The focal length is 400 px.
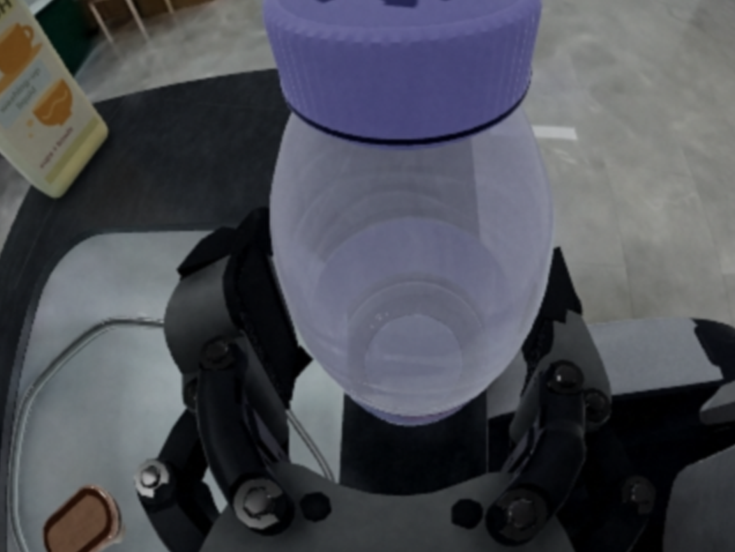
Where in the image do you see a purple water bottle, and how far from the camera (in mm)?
(457,244), 53 mm

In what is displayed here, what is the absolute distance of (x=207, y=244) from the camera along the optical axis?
0.090m

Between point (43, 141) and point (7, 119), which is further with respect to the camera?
point (43, 141)

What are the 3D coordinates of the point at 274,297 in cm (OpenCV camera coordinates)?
(-2.7, 0.6, 11.1)

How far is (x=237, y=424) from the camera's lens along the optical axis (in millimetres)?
67

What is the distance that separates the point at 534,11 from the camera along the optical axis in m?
0.032

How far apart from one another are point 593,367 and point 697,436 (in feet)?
1.962

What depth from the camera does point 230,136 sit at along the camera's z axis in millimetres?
318

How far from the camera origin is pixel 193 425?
85 millimetres

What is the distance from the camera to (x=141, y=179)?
0.312m

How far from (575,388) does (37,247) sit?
1.428 ft

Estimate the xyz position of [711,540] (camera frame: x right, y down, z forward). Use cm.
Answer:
(17.1, 14.1, 11.7)

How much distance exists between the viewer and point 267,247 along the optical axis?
0.101 m

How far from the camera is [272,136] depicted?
311mm

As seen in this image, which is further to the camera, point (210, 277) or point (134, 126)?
point (134, 126)

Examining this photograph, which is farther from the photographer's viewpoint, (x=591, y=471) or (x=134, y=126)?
(x=134, y=126)

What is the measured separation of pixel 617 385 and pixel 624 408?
63 mm

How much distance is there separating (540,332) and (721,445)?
24.0 cm
